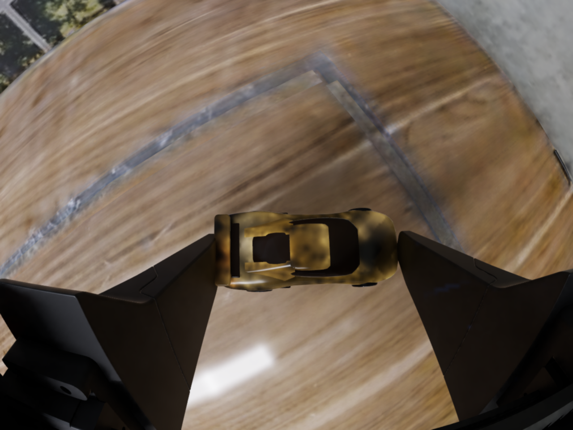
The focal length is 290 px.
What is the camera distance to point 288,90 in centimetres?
24.3

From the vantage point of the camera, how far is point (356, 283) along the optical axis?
10.3 cm

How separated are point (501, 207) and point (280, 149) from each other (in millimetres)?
217

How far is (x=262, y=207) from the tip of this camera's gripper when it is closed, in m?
0.115

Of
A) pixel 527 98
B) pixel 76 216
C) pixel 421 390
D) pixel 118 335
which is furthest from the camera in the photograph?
pixel 527 98

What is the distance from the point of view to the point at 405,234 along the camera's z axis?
102mm

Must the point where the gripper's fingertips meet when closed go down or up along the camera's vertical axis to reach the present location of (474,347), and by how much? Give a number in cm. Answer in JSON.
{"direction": "down", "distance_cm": 2.4}

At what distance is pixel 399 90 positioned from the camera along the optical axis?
248mm

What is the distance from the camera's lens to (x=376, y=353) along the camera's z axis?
0.659ft

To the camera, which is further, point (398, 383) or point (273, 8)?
point (273, 8)

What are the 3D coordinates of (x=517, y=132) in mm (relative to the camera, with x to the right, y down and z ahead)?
(260, -93, 247)

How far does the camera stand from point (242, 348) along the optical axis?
20.0cm

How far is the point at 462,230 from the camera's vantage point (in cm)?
22.2

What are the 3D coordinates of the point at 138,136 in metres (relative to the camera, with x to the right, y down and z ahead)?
(-0.132, -0.070, 0.231)

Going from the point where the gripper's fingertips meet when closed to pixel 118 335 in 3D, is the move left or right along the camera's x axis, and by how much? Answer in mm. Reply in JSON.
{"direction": "left", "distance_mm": 38}

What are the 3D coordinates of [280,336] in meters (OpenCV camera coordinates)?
(-0.004, 0.090, 0.202)

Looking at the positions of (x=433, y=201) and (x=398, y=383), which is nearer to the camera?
(x=398, y=383)

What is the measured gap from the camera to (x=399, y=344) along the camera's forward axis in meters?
0.202

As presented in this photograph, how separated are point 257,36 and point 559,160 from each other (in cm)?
38.7

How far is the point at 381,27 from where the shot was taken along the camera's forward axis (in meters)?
0.266

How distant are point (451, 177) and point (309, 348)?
7.47 inches

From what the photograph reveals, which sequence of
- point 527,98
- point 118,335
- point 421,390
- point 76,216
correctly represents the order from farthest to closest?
point 527,98, point 76,216, point 421,390, point 118,335

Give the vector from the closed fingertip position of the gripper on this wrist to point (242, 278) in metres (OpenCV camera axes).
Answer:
(-0.023, 0.011, -0.010)

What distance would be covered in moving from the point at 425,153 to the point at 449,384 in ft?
0.688

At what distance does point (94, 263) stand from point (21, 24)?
0.332 meters

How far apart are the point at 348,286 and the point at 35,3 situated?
475mm

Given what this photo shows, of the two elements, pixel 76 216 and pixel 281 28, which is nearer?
pixel 76 216
